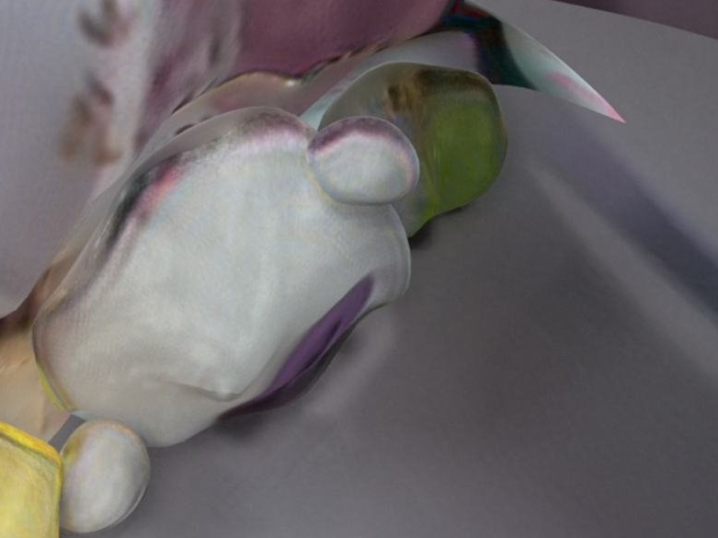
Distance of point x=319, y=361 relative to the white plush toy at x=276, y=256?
99 mm

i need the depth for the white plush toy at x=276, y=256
295 mm

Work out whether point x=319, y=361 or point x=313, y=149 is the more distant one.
Point x=319, y=361

